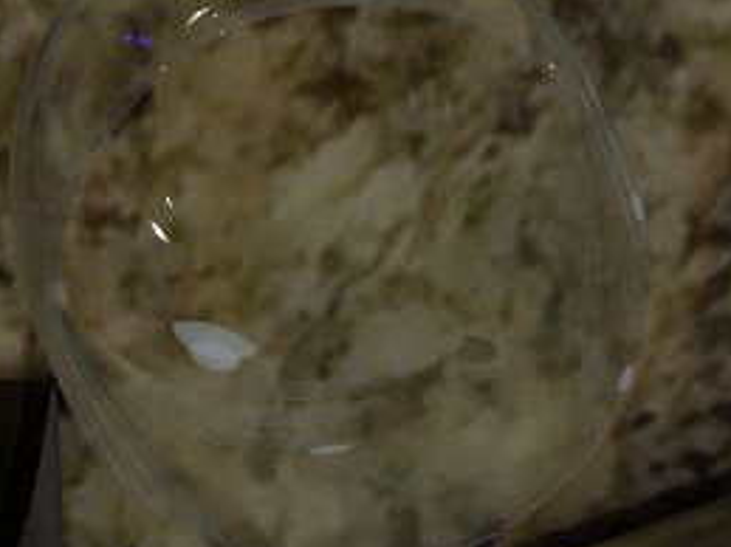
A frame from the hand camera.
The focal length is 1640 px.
Seen from the camera, the drinking glass at (238, 215) lies at a depth of 27.3 centimeters.
The estimated distance from the drinking glass at (238, 215) to point (650, 100) is 7.3 centimeters.
Measured from the camera, point (695, 269) is 29.5 centimeters away.
In this image, the depth of point (540, 523) is roughly 30.4 centimeters.
Relative to the camera, point (701, 351) sits at a depth of 29.9 centimeters.
The estimated depth of point (526, 539) from the camera is 30.4 centimeters.
The 3D distance between point (695, 269) and point (577, 477) comes to 4.3 centimeters.
Point (577, 477) lies at roughly 30.2 centimeters from the camera.
